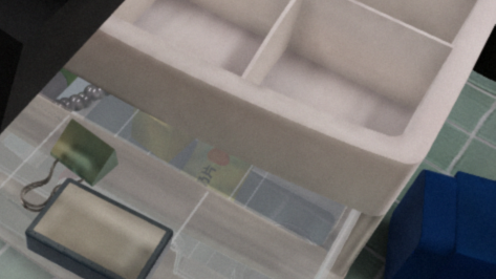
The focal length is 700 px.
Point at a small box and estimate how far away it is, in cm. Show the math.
Position in the image: (125, 262)
Opposite edges: (42, 208), (156, 269)
Span in pixels = sqrt((156 - 42)**2 + (269 - 208)**2) = 129 px
True span ~ 5.3 cm
Depth = focal length * true span / span in pixels = 700 * 5.3 / 129 = 28.8 cm
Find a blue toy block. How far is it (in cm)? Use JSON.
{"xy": [459, 264], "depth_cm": 40.3}
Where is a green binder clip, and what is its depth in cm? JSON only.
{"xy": [91, 168], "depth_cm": 30.7}
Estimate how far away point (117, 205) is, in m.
0.29
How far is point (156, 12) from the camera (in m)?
0.29
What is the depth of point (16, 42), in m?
0.10
